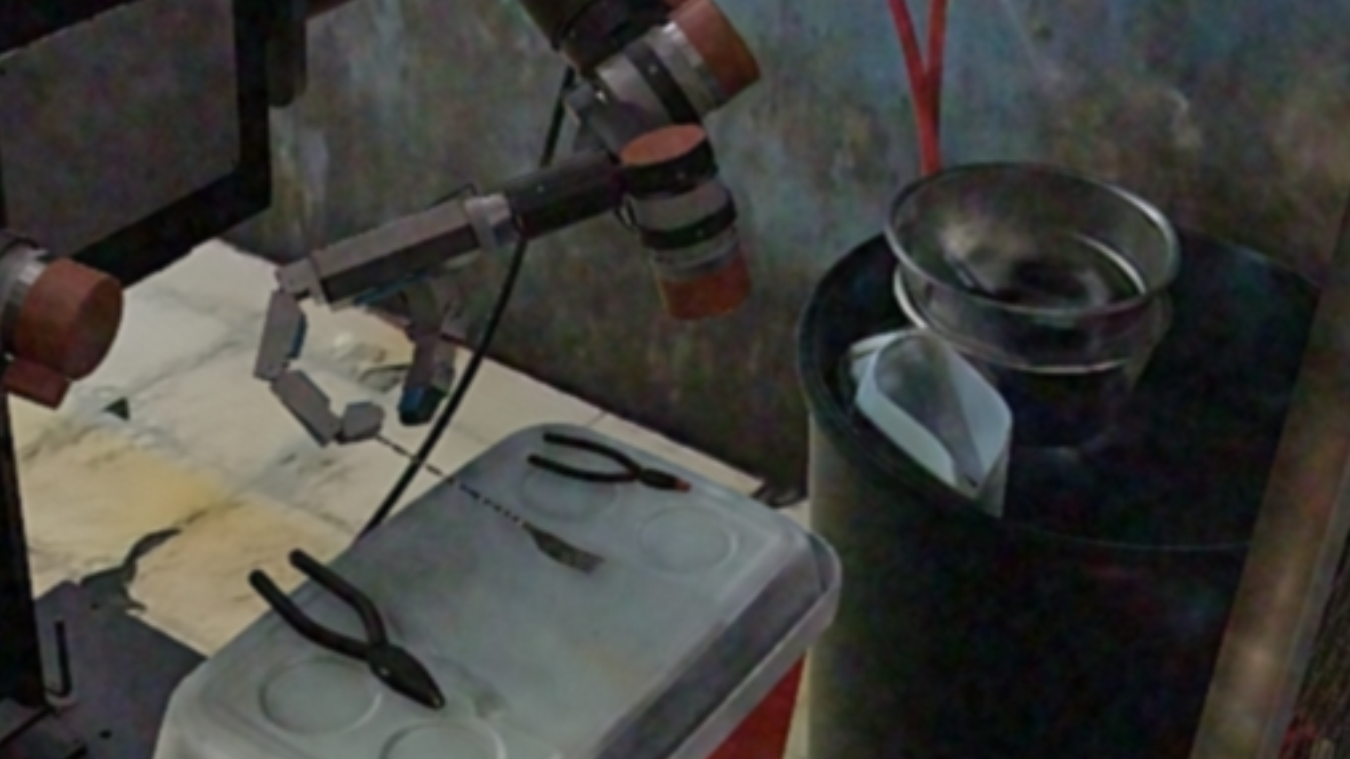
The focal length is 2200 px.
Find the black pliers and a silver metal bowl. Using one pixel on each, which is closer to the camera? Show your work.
Black pliers: at (392, 669), depth ≈ 142.0 cm
Silver metal bowl: at (1071, 246), depth ≈ 250.9 cm
Depths: 142.0 < 250.9
Closer: black pliers
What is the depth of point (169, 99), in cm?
164.1
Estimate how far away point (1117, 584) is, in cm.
214.0
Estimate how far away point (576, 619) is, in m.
1.494
